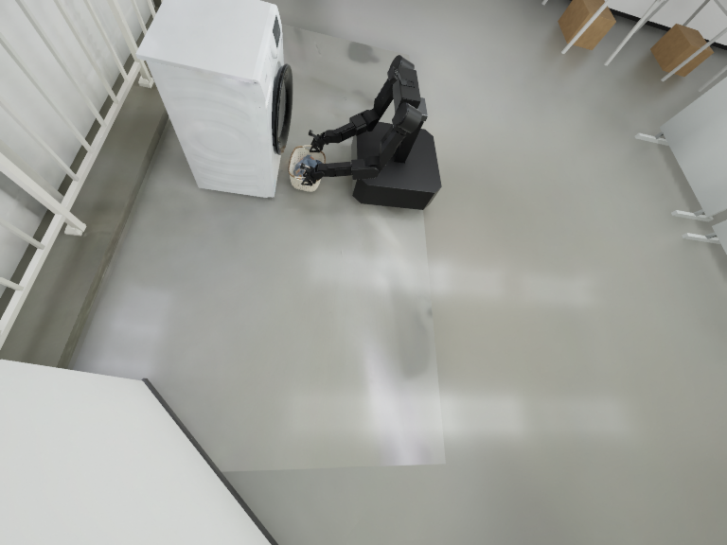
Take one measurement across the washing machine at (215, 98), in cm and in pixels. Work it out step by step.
Real span ≈ 74.4 cm
Endpoints: (162, 98), (292, 98)
Span in the image = 292 − 162 = 130 px
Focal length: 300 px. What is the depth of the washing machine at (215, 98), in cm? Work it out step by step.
Distance from the camera = focal length × real span / span in the image = 300 × 74.4 / 130 = 171.7 cm
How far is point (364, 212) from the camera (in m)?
2.203
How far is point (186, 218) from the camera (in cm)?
189.4
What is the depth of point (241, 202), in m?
2.019
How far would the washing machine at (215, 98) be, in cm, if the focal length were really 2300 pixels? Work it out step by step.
Distance from the camera = focal length × real span / span in the image = 2300 × 74.4 / 130 = 1316.3 cm
